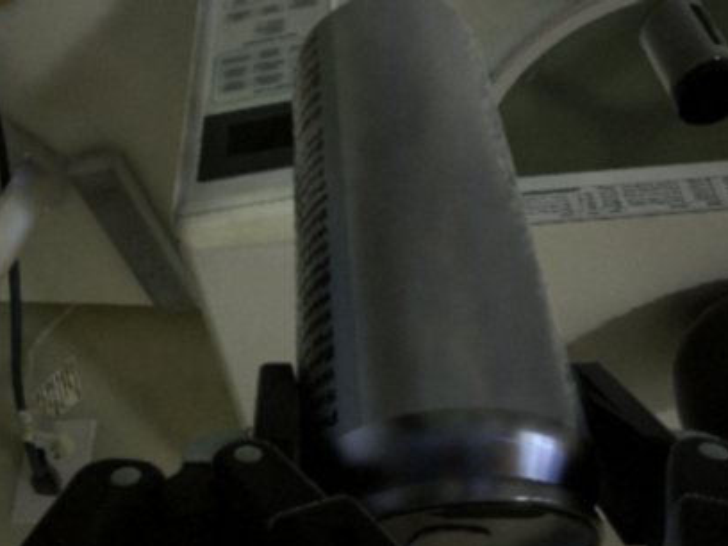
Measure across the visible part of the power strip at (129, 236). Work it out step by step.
Actual size ≈ 5.2 cm
Endpoints: (114, 247), (156, 219)
Size in pixels = √((156 − 114)² + (247 − 219)²) = 50 px
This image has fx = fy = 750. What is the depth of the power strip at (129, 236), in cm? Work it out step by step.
Distance from the camera = focal length × actual size ÷ size in pixels = 750 × 5.2 ÷ 50 = 78.0 cm
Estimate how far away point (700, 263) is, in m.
0.365
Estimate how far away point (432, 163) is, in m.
0.160
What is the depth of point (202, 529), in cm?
11.1
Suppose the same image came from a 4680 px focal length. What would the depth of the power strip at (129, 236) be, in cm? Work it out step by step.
Distance from the camera = focal length × actual size ÷ size in pixels = 4680 × 5.2 ÷ 50 = 486.7 cm
